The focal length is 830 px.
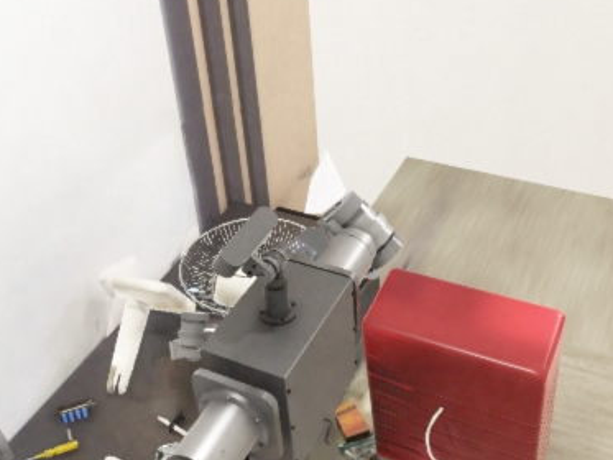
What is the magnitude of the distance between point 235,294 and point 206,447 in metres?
0.94

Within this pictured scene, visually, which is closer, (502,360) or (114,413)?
(114,413)

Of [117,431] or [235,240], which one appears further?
[117,431]

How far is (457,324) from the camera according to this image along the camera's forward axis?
2310mm

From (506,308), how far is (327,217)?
77.5 cm

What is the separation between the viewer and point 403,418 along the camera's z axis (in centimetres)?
259.4

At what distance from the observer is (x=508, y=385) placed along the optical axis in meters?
2.24

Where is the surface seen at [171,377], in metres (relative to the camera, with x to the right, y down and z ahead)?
(-0.348, 0.380, 2.142)

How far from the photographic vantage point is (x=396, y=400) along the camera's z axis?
253.8 centimetres

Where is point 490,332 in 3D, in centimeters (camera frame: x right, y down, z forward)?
(49.8, 27.8, 227.7)

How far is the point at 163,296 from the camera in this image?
7.020 ft

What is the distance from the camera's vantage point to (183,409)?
2.05 meters

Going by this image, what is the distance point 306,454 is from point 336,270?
348mm

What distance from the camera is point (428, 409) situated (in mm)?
2499

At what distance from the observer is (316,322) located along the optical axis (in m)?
1.48

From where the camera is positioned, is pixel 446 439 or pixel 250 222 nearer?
pixel 250 222

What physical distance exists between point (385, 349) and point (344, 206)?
731mm
